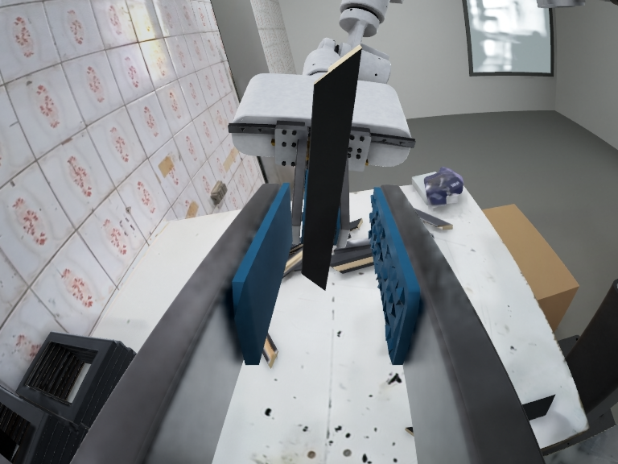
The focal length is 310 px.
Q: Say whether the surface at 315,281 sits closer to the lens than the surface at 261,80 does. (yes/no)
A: yes
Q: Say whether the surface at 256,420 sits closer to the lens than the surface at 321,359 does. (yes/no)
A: yes
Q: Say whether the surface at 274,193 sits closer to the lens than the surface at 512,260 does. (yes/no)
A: yes
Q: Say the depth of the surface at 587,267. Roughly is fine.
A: 125 centimeters
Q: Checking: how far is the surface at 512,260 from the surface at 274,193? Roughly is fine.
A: 45 centimeters
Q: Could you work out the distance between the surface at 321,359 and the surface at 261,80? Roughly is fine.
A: 32 centimeters
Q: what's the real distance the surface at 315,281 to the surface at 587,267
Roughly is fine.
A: 189 centimeters
